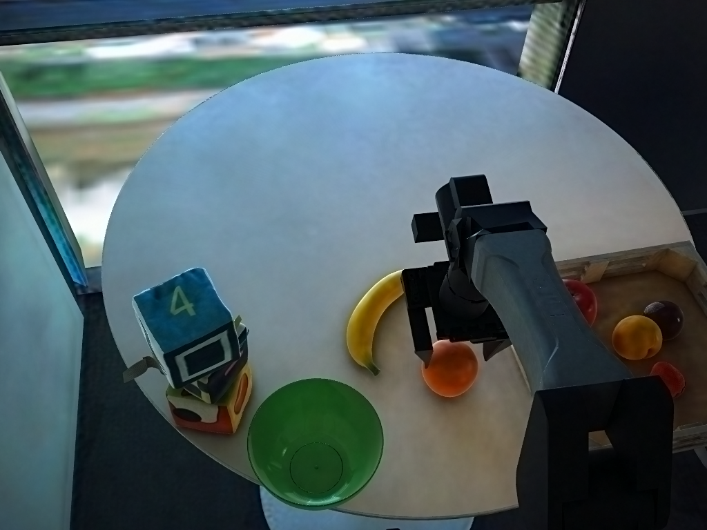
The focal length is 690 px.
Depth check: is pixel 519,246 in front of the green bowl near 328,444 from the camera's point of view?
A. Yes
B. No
A.
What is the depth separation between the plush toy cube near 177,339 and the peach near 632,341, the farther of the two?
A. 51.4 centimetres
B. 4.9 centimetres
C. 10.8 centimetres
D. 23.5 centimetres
D.
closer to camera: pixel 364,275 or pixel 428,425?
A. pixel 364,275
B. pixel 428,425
B.
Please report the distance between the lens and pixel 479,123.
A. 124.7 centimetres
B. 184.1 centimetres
A.
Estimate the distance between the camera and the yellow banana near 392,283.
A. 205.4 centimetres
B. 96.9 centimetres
B.
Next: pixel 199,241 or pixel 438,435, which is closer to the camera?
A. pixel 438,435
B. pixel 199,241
A.
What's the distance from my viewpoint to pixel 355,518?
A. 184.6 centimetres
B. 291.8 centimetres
A.
